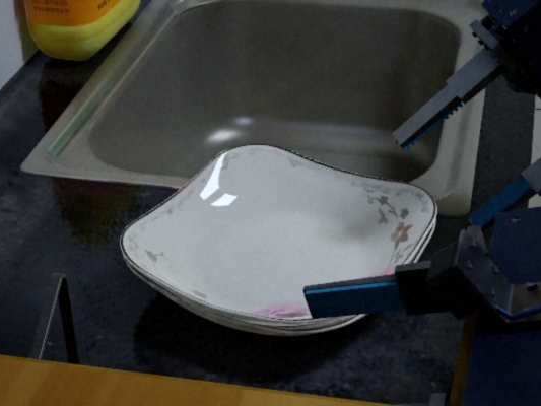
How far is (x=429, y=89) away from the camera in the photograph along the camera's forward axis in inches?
47.49

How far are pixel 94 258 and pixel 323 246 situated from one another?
0.167 metres

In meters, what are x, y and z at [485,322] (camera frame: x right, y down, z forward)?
(0.091, 0.051, 0.468)

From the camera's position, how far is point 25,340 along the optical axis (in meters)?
0.726

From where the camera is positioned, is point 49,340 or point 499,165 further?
point 499,165

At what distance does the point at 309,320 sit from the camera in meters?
0.659

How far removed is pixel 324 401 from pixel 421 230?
533mm

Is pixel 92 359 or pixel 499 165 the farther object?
pixel 499 165

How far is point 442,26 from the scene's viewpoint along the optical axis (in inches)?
45.73

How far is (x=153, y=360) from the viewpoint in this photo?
2.309ft

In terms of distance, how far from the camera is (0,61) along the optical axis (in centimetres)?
103.0

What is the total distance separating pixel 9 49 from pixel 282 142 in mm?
359

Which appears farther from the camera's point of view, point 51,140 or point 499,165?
point 51,140

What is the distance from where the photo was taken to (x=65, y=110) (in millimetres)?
996

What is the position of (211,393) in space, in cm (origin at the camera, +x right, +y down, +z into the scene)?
(-1.2, 3.8, 22.2)

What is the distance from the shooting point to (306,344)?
0.711 meters

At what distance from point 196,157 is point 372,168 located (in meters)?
0.199
